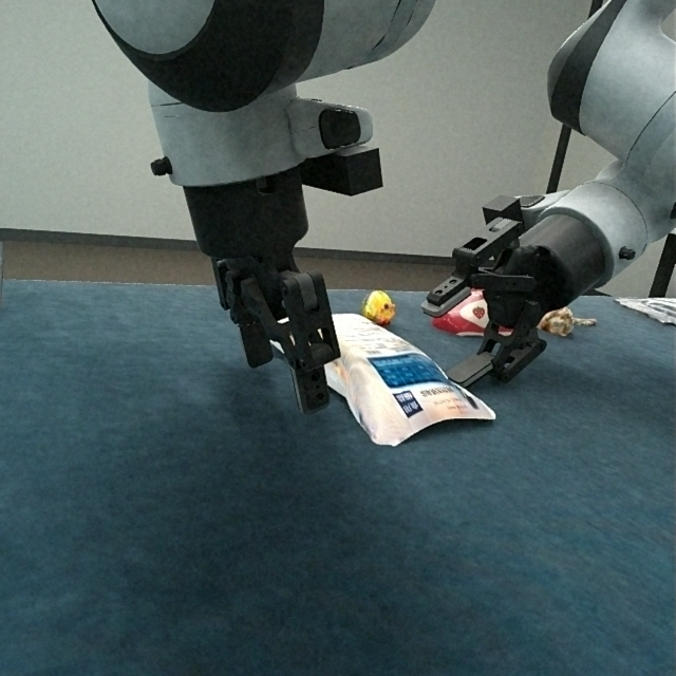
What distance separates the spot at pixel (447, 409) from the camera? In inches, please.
18 inches
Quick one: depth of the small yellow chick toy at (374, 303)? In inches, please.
26 inches
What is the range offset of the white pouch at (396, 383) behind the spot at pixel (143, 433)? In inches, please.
3 inches
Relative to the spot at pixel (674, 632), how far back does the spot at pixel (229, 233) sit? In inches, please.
4 inches
